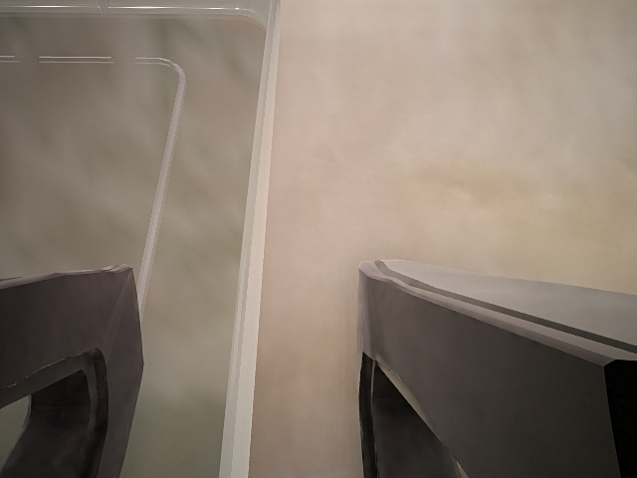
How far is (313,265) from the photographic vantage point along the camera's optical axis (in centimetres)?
10.6

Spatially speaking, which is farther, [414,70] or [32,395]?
[414,70]

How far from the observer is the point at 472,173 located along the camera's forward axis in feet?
0.377

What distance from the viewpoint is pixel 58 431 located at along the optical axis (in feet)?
0.205

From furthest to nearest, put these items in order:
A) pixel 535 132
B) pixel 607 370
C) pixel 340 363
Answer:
1. pixel 535 132
2. pixel 340 363
3. pixel 607 370

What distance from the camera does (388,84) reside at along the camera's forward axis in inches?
4.92

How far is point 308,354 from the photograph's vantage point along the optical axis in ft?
0.325

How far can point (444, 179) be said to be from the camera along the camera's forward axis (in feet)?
0.375

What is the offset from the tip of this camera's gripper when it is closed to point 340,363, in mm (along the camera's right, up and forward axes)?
(13, -10, 23)

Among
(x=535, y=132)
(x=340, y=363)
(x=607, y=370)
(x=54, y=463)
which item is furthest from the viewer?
(x=535, y=132)

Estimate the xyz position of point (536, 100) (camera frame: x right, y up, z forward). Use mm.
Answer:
(44, 28, 123)

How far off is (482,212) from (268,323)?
0.044 meters

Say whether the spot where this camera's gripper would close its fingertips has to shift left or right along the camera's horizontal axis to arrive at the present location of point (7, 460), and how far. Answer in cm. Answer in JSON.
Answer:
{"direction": "left", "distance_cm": 2.2}

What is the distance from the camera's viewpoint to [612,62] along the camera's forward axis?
0.128 m

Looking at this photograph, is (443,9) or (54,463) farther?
(443,9)

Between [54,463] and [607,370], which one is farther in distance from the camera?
[54,463]

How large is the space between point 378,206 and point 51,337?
0.229 feet

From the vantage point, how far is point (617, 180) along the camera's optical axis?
0.114 metres

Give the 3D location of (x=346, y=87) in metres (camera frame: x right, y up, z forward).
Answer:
(0.006, 0.031, 0.125)

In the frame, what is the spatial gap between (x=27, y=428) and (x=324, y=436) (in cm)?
4.5

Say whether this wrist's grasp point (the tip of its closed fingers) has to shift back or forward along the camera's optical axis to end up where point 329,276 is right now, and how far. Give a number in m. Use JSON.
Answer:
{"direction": "forward", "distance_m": 0.030}

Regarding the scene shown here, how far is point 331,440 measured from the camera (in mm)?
93

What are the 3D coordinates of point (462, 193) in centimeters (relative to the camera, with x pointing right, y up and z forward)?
(2.7, 0.8, 11.3)

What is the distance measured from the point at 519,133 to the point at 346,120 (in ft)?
0.111

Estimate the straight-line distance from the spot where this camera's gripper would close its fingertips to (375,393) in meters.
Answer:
0.020

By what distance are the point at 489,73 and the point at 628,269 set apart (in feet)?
0.158

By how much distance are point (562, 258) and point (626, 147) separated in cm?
2.9
